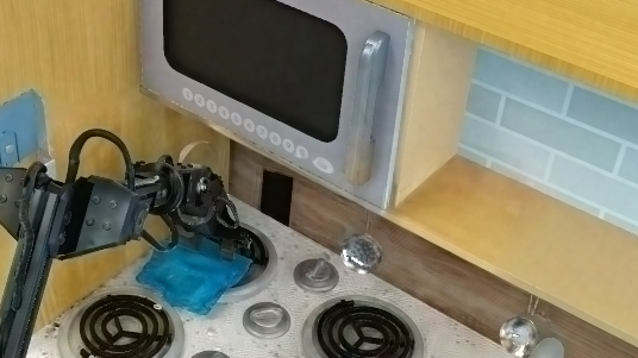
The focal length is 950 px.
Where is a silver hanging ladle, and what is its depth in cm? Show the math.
Pixel: (524, 341)
Edge pixels: (508, 351), (529, 320)
Span in the image = sqrt((529 - 508)^2 + (351 - 320)^2) = 37 px
Real span: about 3.8 cm
Depth = focal length * real span / span in the image = 950 * 3.8 / 37 = 97.6 cm
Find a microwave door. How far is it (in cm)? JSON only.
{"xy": [225, 39], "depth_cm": 91.3}
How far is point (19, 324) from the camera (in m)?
0.641
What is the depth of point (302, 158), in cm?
90.6
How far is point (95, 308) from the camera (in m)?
1.058
